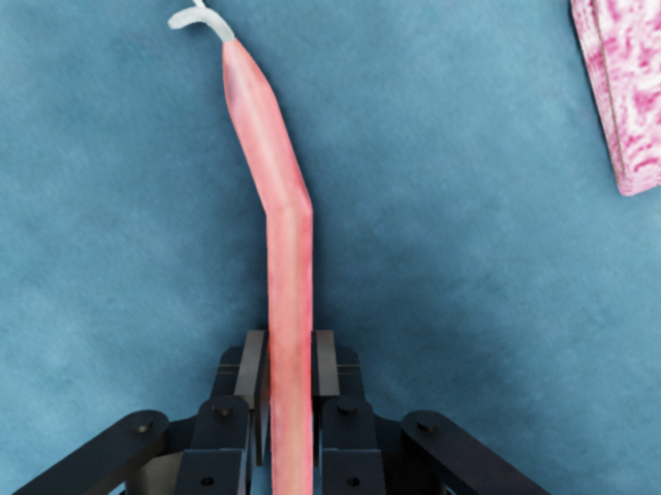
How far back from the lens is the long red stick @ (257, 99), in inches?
Around 6.3 in
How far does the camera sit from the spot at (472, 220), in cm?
Around 18.8 cm
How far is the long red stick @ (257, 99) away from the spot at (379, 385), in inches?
Around 4.0 in
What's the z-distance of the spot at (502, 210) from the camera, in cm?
Around 18.8 cm
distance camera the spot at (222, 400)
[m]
Around 0.150 m
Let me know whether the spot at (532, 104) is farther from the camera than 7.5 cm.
Yes
